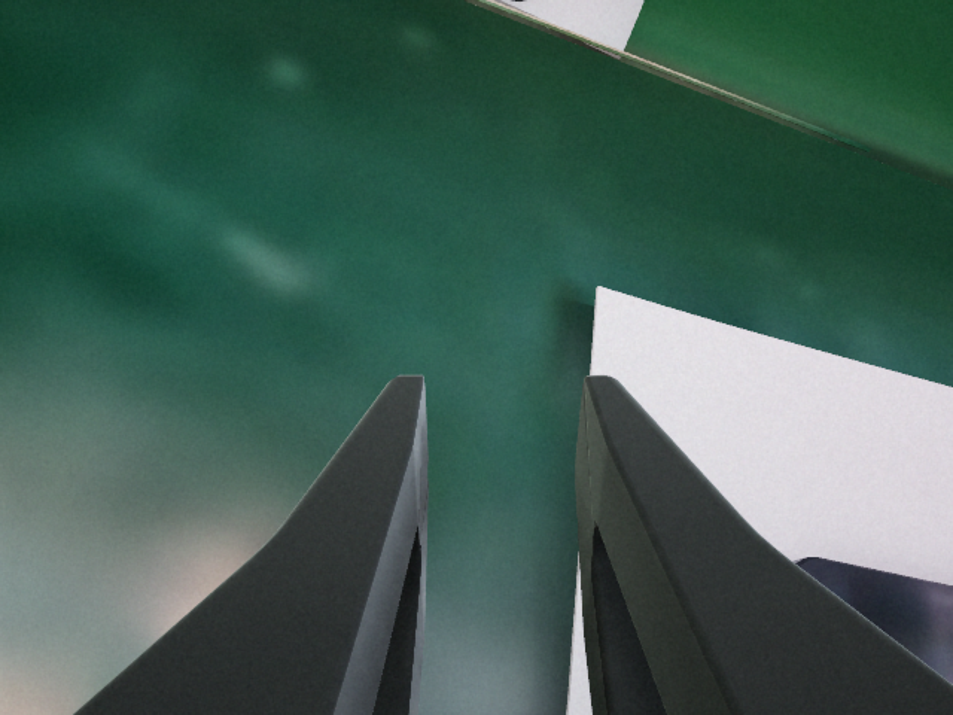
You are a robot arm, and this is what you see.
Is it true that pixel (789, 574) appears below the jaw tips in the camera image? yep
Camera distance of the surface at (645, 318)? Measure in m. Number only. 0.191
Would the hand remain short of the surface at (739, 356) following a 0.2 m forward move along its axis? nope
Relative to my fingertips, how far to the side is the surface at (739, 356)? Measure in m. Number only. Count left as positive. -0.051
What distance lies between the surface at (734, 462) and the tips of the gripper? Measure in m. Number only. 0.101
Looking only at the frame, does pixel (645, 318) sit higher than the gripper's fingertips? yep
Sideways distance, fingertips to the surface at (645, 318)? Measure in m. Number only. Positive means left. -0.032
